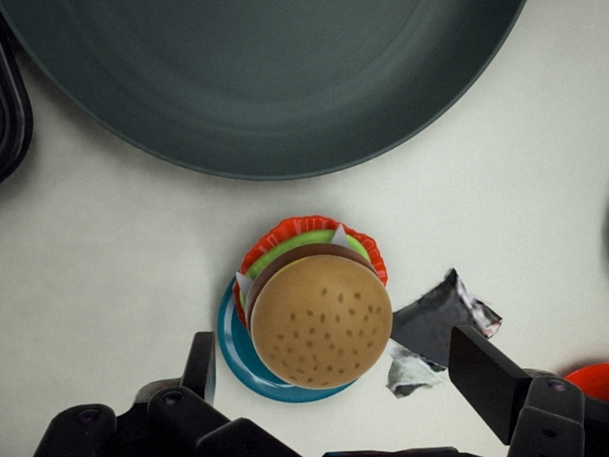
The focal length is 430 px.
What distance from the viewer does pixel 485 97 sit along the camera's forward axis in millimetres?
243

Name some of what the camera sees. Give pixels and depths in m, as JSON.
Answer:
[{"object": "toy hamburger", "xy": [302, 290], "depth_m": 0.175}]

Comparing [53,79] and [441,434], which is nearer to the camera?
[53,79]

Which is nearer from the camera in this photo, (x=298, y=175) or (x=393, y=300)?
(x=298, y=175)

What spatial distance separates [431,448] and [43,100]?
232mm

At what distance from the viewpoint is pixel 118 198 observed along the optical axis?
0.228m

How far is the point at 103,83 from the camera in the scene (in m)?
0.201

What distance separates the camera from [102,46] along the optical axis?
8.09 inches

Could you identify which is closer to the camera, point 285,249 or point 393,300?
point 285,249

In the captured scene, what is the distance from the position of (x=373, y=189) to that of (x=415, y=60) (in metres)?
0.071

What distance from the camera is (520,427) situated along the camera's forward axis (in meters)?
0.093

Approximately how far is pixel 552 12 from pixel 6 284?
335 mm

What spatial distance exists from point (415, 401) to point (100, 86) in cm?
25.7

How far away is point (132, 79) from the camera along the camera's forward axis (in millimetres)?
210

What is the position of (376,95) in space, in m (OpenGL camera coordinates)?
(0.037, 0.070, -0.228)

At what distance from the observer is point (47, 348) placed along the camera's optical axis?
24.1 cm

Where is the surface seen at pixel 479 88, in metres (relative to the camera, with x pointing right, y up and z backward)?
(0.096, 0.077, -0.241)

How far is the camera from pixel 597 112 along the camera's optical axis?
253 millimetres
